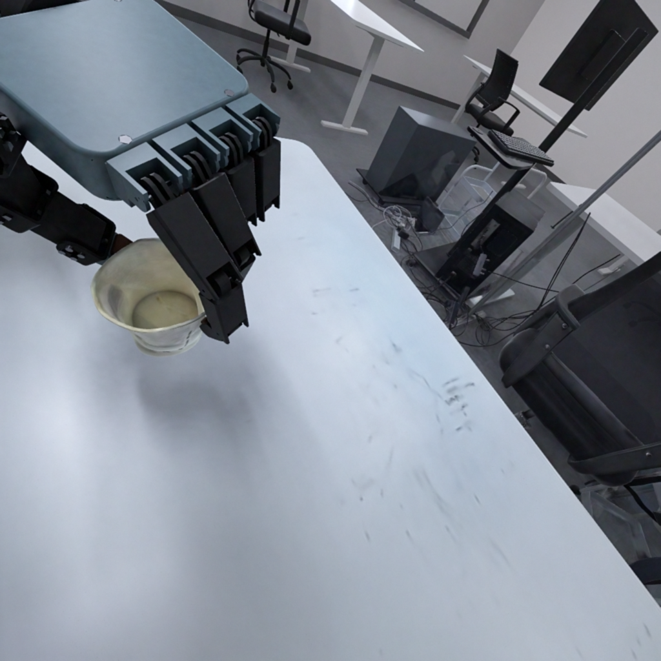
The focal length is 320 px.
> Give me the depth of point (49,10).
Roughly 16.3 cm.
> In this picture, how far from the camera is point (264,487)?
Roughly 28.2 cm.
> Please report the distance between the lens and point (84,244).
Roughly 20.1 cm.
> I'd like the distance from the camera to point (11,266).
Roughly 31.4 cm.
> What depth would a depth sensor at the camera report for point (277,182)?
Roughly 22.3 cm.
> What's the camera depth reading for point (79,487)?
Roughly 23.6 cm.
> What's the spatial distance between point (264,487) and point (84,244)?
Roughly 22.8 cm.
